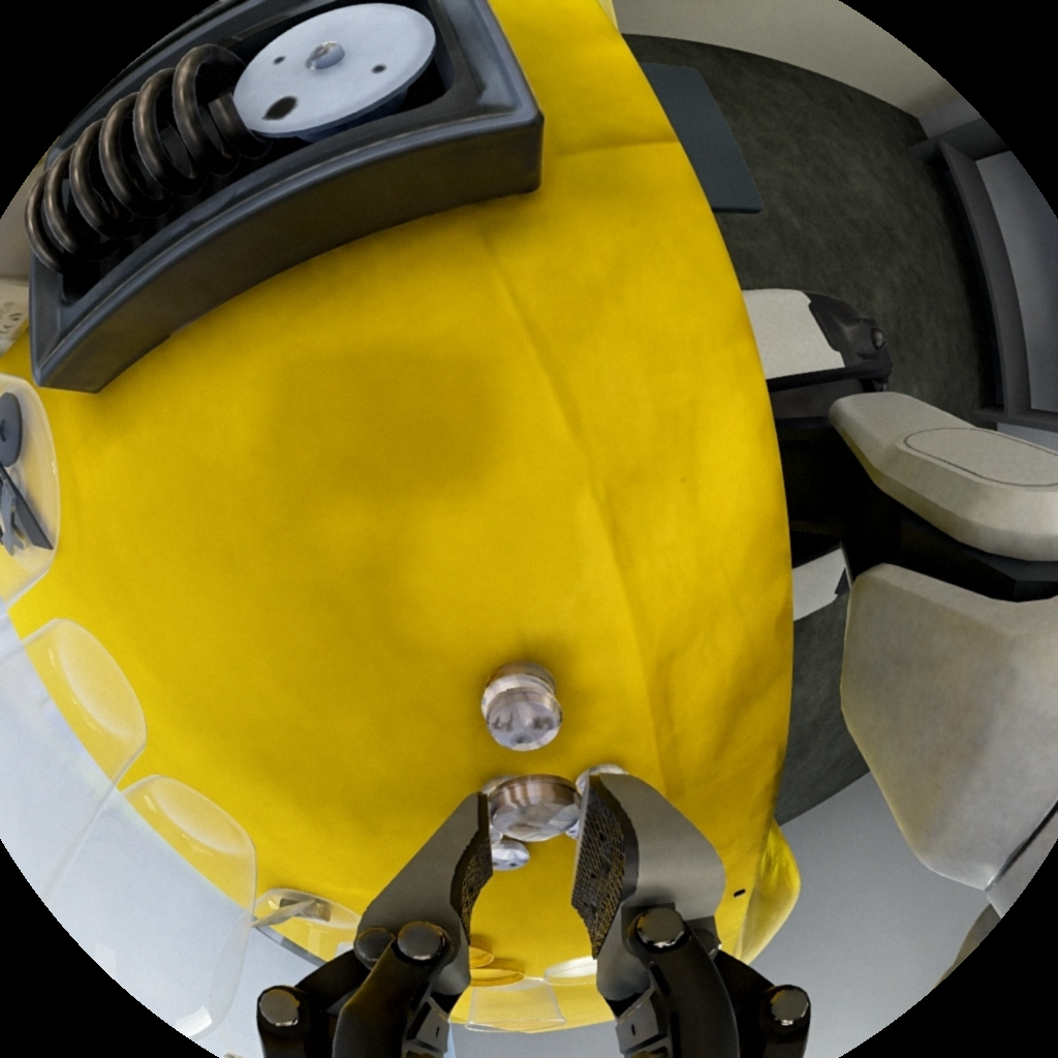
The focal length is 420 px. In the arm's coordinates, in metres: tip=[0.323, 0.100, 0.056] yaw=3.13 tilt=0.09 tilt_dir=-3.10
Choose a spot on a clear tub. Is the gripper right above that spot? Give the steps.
Clear tub: at (532, 992)
Going straight down, the gripper lands at: (524, 725)
Error right in the image ≈ 0.005 m
Error up in the image ≈ -0.408 m
Image right, in the arm's axes = (cos(yaw), sin(yaw)) = (cos(3.13), sin(3.13)) = (-1.000, 0.012)
Image up, in the arm's axes = (-sin(yaw), cos(yaw)) = (-0.012, -1.000)
Move = error right × image right + error up × image up = 0.005 × (-1.000, 0.012) + (-0.408) × (-0.012, -1.000) = (0.000, 0.408) m
New position = tip + move = (0.323, 0.100) + (0.000, 0.408) = (0.323, 0.508) m
Length of the move = √(0.000² + 0.408²) = 0.408 m
Lined up (within 0.02 m)? 0.408 ≥ 0.02, so no
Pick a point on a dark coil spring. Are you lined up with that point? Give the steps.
Dark coil spring: at (228, 155)
Going straight down, the gripper lands at: (524, 725)
Error right in the image ≈ -0.097 m
Error up in the image ≈ 0.197 m
Image right, in the arm's axes = (cos(yaw), sin(yaw)) = (cos(3.13), sin(3.13)) = (-1.000, 0.012)
Image up, in the arm's axes = (-sin(yaw), cos(yaw)) = (-0.012, -1.000)
Move = error right × image right + error up × image up = -0.097 × (-1.000, 0.012) + 0.197 × (-0.012, -1.000) = (0.095, -0.198) m
New position = tip + move = (0.323, 0.100) + (0.095, -0.198) = (0.418, -0.098) m
Length of the move = √(0.095² + (-0.198)²) = 0.220 m
Lined up (within 0.02 m)? 0.220 ≥ 0.02, so no
